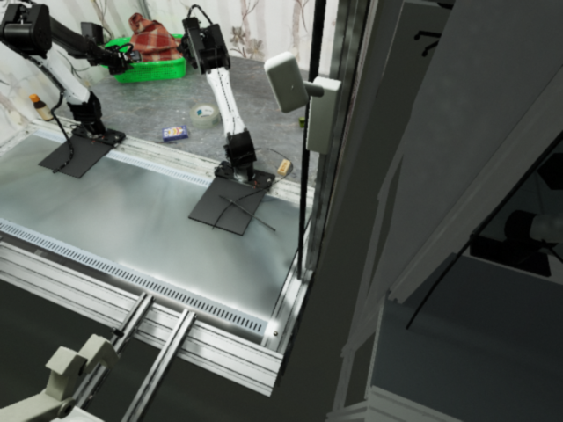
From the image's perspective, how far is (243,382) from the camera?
2.164 ft

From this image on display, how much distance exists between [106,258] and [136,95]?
32.12 inches

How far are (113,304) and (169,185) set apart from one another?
0.40 metres

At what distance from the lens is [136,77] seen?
4.425ft

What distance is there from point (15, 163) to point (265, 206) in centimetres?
90.9

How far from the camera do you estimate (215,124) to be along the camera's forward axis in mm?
1180

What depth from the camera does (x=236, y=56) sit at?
1516 mm

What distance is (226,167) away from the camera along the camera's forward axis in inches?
40.12

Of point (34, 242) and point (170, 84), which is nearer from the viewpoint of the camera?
point (34, 242)

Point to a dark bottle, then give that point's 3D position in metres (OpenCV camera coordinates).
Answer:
(43,113), at (-0.934, -0.382, 1.166)

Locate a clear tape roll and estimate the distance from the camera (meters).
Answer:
[197,110], 1.191 meters

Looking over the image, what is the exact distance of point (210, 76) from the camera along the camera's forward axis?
867 millimetres

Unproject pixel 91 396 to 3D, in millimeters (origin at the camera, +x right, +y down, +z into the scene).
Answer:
(-408, 399, 636)

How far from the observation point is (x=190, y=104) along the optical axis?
1.27 metres

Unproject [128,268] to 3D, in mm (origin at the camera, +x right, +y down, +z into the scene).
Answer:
(-418, 158, 813)

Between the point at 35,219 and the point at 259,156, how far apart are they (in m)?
0.73

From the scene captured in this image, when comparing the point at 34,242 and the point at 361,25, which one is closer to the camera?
the point at 361,25

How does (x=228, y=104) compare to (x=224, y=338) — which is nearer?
(x=224, y=338)

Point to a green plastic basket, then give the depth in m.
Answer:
(135,77), 1.347 m

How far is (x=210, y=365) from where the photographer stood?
68.8 centimetres
